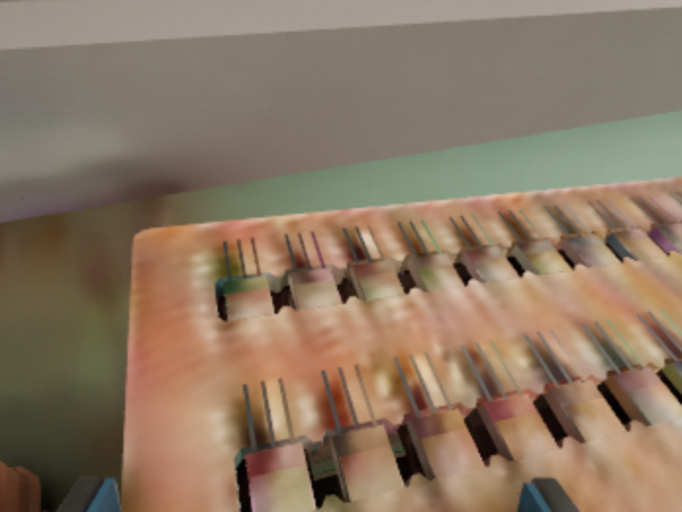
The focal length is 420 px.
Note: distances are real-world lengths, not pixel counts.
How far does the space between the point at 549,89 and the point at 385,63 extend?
0.554 feet

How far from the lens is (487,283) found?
0.554 feet

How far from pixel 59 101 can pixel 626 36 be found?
0.416 m

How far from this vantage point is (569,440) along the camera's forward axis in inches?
5.16

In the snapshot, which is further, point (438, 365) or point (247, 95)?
point (247, 95)

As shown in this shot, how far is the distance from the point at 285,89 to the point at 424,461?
0.229m

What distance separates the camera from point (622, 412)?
16.2cm

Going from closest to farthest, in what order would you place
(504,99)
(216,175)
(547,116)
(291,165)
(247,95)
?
(247,95) → (216,175) → (291,165) → (504,99) → (547,116)

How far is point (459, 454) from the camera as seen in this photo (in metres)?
0.123

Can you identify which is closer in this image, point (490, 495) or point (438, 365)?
point (490, 495)

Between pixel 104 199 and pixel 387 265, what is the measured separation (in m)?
0.210

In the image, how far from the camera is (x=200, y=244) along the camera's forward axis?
16.1cm

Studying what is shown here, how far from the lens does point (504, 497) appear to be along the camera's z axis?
0.384ft

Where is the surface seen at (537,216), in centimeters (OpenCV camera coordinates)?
(8.9, -1.8, 20.1)

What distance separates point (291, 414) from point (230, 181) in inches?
8.62

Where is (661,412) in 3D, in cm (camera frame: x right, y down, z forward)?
(10.1, 5.0, 14.2)

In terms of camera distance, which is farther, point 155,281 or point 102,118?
point 102,118

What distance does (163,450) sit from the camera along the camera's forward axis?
11.1 centimetres

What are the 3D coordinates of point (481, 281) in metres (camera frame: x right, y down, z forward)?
(0.054, 0.010, 0.171)

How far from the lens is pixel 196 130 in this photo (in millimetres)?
264

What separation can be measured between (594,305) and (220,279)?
0.143 metres

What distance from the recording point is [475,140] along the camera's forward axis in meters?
0.382

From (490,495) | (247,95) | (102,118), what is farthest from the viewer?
(247,95)
